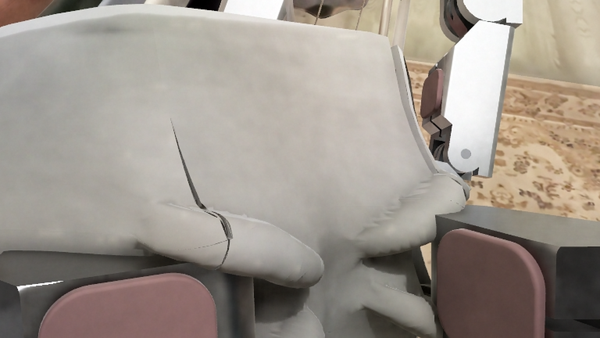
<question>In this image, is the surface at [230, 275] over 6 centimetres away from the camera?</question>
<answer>yes</answer>
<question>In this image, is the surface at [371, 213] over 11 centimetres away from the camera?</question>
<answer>yes</answer>
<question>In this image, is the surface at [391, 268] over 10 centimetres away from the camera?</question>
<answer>yes</answer>
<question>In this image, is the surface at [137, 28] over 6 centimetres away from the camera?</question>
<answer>yes</answer>
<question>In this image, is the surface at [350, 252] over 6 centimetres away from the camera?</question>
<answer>yes</answer>
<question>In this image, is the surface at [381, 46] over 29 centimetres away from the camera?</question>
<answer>no</answer>
